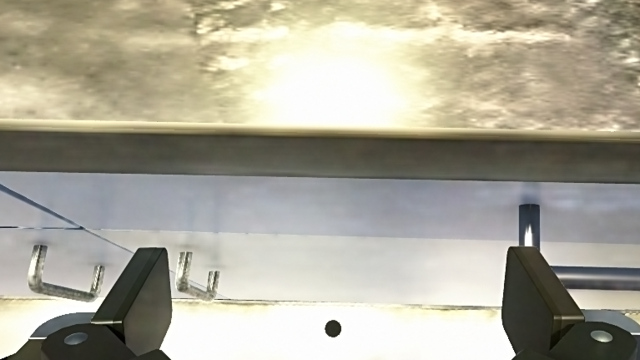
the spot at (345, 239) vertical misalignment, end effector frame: Down: 0.06 m
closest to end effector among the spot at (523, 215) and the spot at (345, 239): The spot at (523, 215)
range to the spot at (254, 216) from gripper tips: 0.12 m
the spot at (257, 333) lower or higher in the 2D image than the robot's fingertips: Lower
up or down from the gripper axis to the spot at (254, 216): Down
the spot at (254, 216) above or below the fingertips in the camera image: Above
